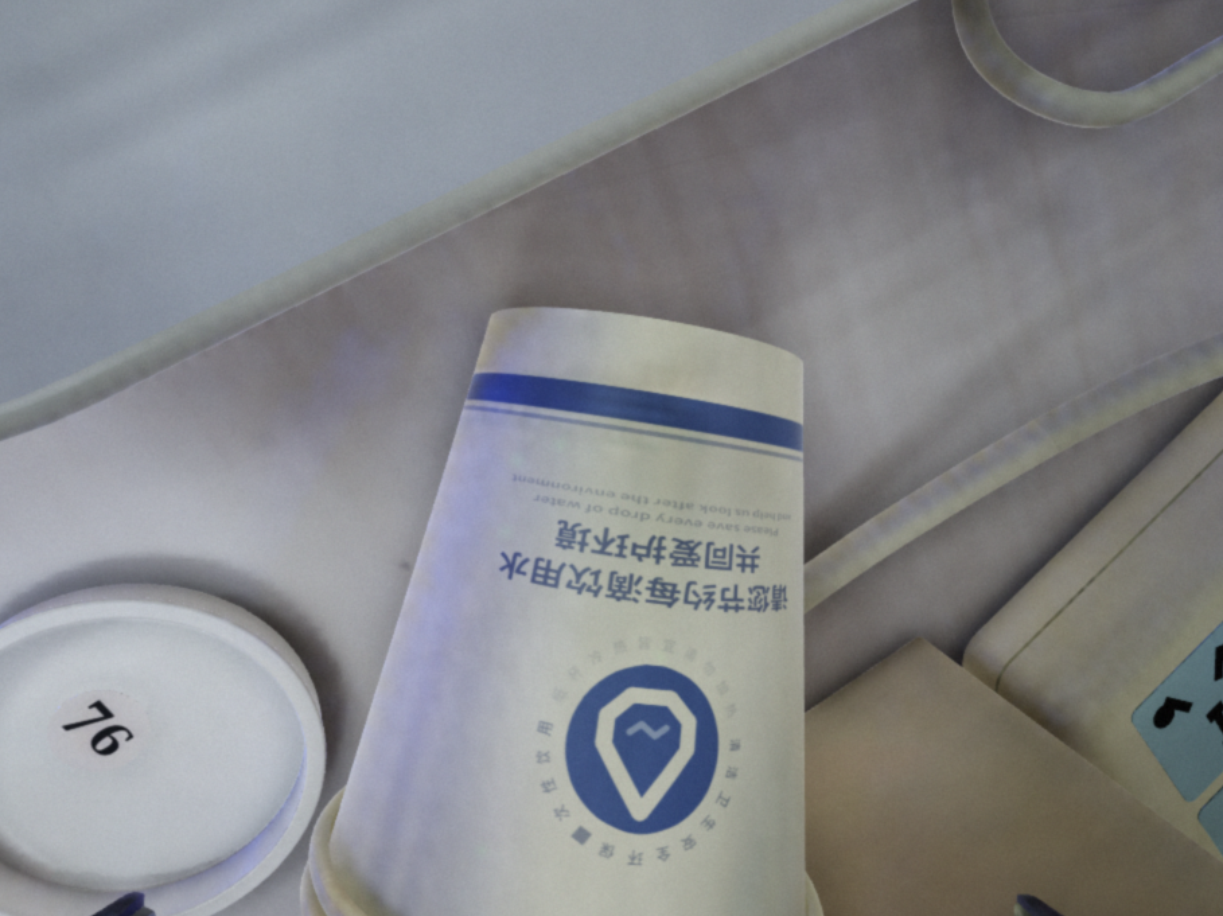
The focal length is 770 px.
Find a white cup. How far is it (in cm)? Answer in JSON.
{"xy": [627, 788], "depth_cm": 8.9}
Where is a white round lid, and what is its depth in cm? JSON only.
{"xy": [121, 783], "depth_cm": 14.2}
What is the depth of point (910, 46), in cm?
15.4
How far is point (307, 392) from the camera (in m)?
0.137
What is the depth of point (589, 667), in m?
0.092
